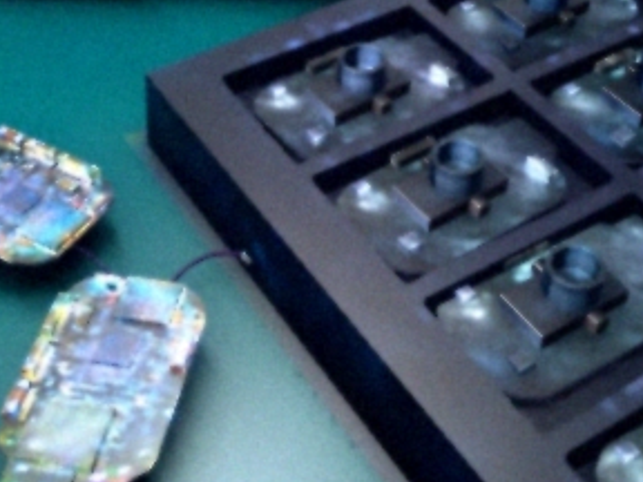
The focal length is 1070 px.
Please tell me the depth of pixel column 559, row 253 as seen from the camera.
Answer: 25.9 cm
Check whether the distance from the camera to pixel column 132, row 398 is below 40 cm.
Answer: Yes
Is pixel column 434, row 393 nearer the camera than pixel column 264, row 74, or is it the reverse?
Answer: Pixel column 434, row 393
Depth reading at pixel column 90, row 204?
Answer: 30.1 cm
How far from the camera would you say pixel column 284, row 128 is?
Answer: 31.0 cm
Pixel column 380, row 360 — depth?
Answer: 24.8 cm
